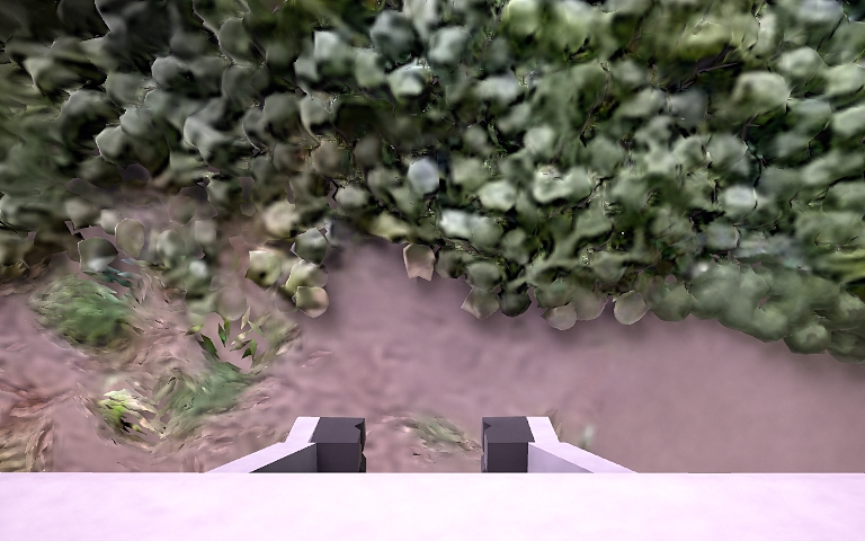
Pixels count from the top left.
How far is pixel (725, 395) laterally from where the fingertips are?
A) right: 11.4 centimeters
B) left: 11.4 centimeters

A

Straight-line distance, gripper fingertips to pixel (714, 241)?
A) 14.8 centimeters
B) 22.5 centimeters
C) 34.4 centimeters

A

Pixel (844, 440) is on the left or the right of the end effector?
A) left
B) right

B

Along the direction of approach, how far does pixel (844, 440) lie ahead of the tips?
A) 19.7 centimeters
B) 11.2 centimeters
C) 34.7 centimeters
D) 6.3 centimeters

B

I need the approach-axis distance from the fingertips to pixel (725, 395).
A) 11.2 centimeters
B) 16.6 centimeters
C) 5.1 centimeters
D) 7.6 centimeters

A

